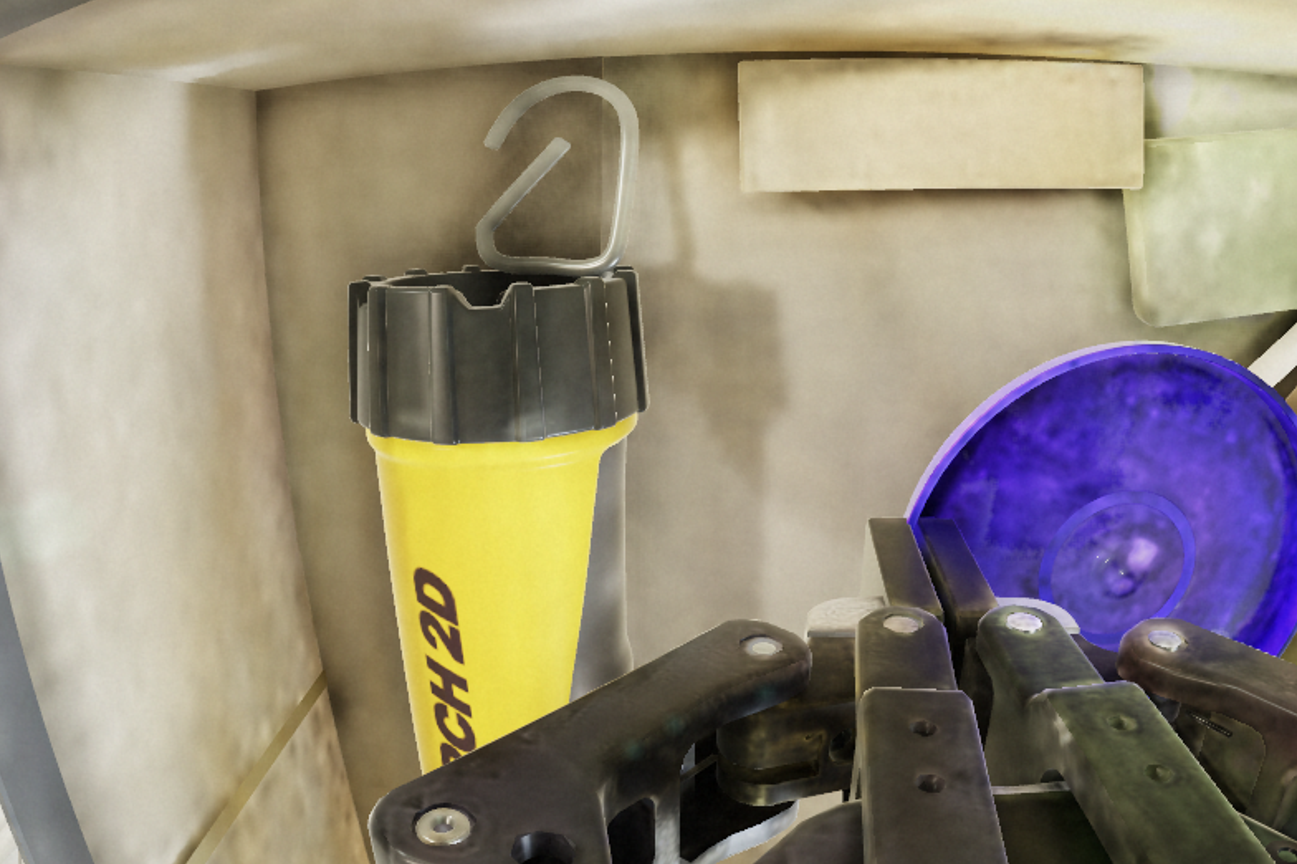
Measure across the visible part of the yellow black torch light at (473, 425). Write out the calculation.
Physical size ≈ 4.6 cm
Endpoints: (365, 430), (636, 419)
Size in pixels = √((636 - 365)² + (430 - 419)²) = 271 px
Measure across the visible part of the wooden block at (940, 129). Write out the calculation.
Physical size ≈ 2.4 cm
Endpoints: (940, 59), (941, 188)
Size in pixels = √((941 - 940)² + (188 - 59)²) = 129 px
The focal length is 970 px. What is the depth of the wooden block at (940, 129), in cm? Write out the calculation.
Depth = focal length × physical size / size in pixels = 970 × 2.4 / 129 = 18.0 cm
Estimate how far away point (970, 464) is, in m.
0.16
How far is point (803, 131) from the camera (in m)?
0.17
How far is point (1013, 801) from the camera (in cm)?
8.7
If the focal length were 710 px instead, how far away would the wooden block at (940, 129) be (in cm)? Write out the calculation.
Depth = focal length × physical size / size in pixels = 710 × 2.4 / 129 = 13.2 cm
